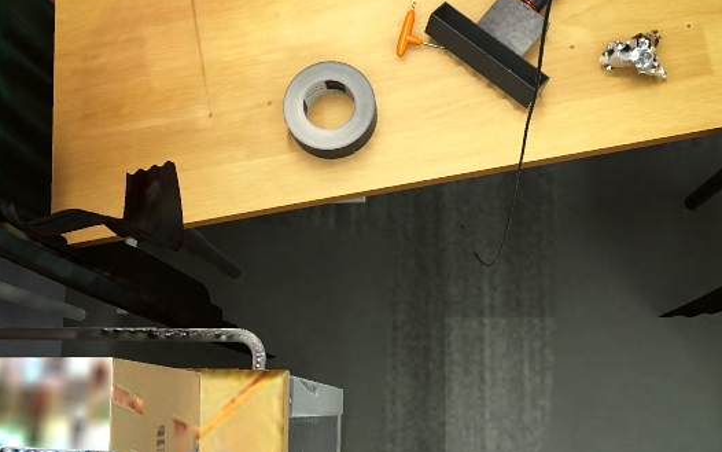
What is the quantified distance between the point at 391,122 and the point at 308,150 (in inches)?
4.83

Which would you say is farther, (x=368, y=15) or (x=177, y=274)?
(x=177, y=274)

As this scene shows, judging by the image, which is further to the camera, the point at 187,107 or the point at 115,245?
the point at 115,245

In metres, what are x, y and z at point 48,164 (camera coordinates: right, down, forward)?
(-0.618, -0.122, 1.733)

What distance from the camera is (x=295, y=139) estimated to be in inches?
47.06

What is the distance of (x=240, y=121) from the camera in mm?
1239

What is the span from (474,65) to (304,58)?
24.1cm

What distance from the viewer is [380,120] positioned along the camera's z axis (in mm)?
1221

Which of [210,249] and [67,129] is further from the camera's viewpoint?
[210,249]

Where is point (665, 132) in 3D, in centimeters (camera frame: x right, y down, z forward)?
(40.6, -12.5, 118.2)

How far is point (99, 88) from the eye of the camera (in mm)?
1269

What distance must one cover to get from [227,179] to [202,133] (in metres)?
0.08

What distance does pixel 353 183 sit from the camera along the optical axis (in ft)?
3.96

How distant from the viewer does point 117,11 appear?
1.29m

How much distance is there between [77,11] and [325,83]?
403mm

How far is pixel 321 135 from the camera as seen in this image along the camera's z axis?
1176 mm

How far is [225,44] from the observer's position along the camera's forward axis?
1.27 meters
